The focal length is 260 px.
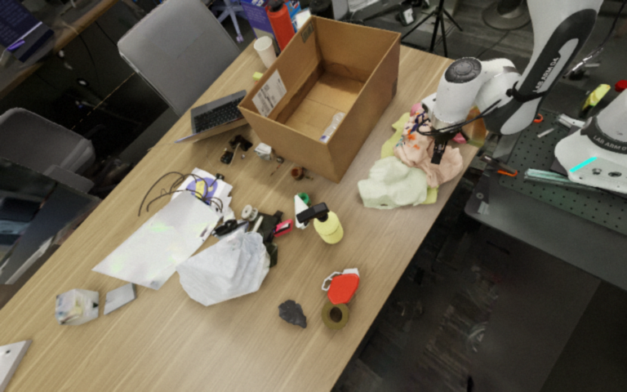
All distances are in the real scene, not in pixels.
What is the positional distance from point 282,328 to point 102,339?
2.212ft

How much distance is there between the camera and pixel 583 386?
112.8 centimetres

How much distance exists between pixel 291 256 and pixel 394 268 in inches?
13.52

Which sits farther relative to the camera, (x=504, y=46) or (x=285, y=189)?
(x=504, y=46)

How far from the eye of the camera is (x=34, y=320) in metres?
1.039

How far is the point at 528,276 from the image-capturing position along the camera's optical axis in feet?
4.331

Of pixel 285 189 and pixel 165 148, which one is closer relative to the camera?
pixel 285 189

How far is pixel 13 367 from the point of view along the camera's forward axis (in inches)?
37.93

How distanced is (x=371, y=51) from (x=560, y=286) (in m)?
1.411

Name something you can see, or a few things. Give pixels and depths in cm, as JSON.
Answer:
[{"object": "laptop", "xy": [206, 126], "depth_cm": 123.3}, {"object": "plastic bag", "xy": [211, 272], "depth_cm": 72.4}, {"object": "white cup", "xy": [264, 42], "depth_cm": 125.4}, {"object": "cardboard box", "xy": [318, 72], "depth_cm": 116.7}, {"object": "white sheet", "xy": [158, 260], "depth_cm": 96.5}]

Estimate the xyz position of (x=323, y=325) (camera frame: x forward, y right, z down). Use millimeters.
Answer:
(809, 31, 396)

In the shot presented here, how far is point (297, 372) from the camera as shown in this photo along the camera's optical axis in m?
0.775

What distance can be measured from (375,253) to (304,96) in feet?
2.417

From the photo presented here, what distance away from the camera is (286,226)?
3.046 feet

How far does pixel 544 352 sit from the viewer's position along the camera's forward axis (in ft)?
3.926

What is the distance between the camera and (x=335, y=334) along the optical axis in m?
0.793

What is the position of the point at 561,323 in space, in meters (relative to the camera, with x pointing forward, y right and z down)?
(1.222, 1.145, 0.590)
